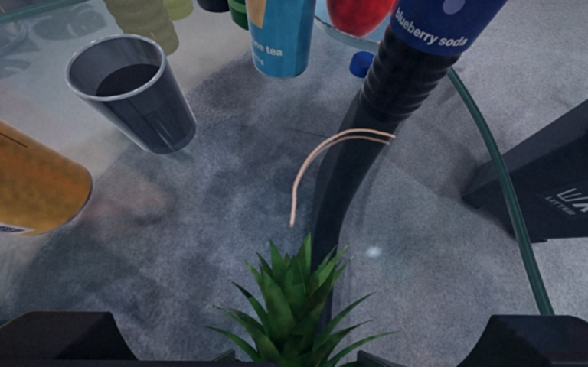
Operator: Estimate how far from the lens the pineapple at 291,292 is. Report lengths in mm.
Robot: 115 mm
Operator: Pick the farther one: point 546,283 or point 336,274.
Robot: point 546,283
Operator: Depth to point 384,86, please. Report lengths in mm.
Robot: 188 mm
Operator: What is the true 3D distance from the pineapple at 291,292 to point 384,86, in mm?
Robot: 180 mm
